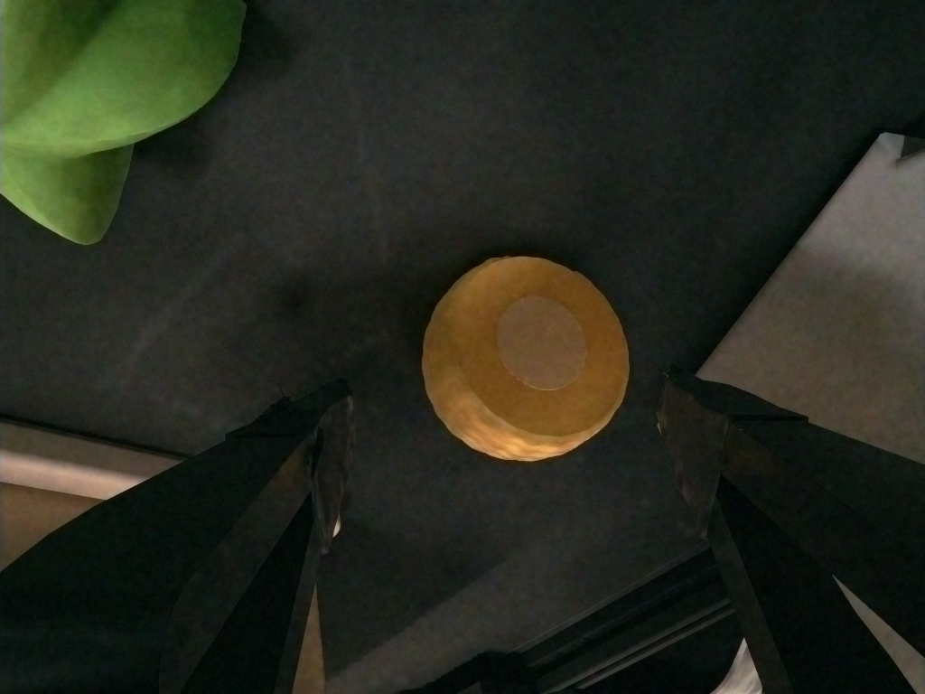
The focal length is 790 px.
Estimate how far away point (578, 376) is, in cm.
14.3
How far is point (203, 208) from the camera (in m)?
0.132
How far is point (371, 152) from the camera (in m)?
0.131
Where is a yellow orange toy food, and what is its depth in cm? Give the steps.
Position in the image: (546, 390)
Opposite edges: (422, 354), (628, 363)
Size in the image = sqrt((628 - 422)^2 + (363 - 354)^2) = 206 px
True size: about 3.8 cm
Depth = focal length * true size / size in the image = 790 * 3.8 / 206 = 14.6 cm
